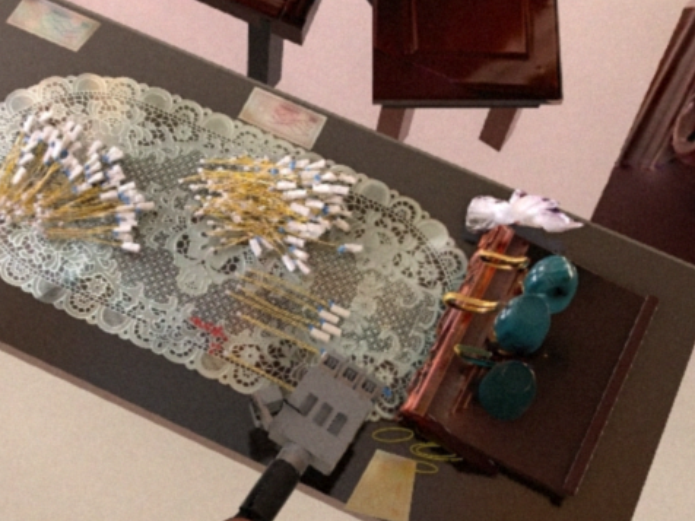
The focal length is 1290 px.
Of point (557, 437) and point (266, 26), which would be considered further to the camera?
point (266, 26)

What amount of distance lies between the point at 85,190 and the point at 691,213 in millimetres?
1020

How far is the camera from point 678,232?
7.258 feet

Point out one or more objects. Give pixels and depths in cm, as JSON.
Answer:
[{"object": "dark wooden side table", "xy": [482, 26], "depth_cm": 237.2}, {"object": "dark teal cup", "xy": [510, 393], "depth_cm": 184.7}]

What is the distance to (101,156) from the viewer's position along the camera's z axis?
204.0 centimetres

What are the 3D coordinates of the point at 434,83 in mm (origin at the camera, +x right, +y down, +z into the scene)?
(156, -318, 2324)

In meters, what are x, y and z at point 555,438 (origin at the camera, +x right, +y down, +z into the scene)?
(0.303, 0.260, 1.916)

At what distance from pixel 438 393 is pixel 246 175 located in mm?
461

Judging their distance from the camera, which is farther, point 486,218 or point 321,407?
point 486,218

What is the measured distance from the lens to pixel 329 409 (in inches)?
70.04

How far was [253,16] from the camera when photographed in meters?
2.377

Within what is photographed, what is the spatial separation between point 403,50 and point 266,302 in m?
0.618

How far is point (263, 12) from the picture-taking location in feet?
7.631

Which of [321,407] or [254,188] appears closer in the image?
[321,407]

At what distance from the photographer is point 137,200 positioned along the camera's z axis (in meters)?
2.024

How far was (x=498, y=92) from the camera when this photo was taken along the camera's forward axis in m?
2.326

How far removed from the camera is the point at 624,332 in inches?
78.18

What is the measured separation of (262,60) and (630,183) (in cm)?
75.0
